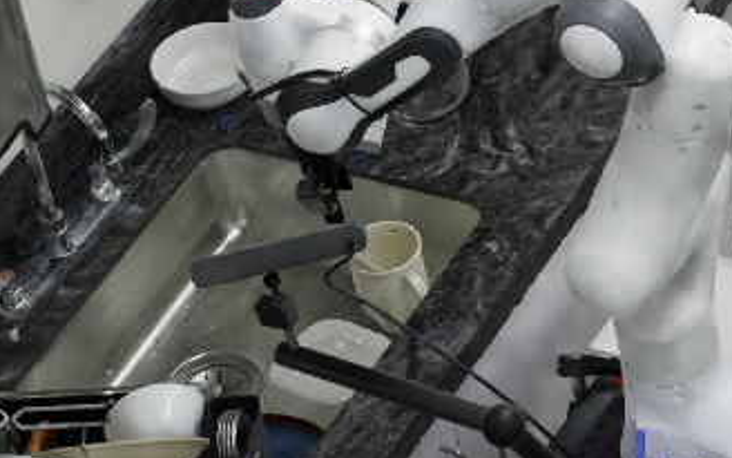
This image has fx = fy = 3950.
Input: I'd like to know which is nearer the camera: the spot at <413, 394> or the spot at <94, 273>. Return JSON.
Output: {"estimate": "spot at <413, 394>"}
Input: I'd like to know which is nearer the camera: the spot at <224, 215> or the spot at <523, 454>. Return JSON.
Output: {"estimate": "spot at <523, 454>"}
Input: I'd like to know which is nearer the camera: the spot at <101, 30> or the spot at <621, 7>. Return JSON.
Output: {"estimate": "spot at <621, 7>"}
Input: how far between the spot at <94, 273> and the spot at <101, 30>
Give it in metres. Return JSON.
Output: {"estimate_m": 0.33}
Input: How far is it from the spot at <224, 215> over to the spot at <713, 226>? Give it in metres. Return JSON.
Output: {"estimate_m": 0.90}
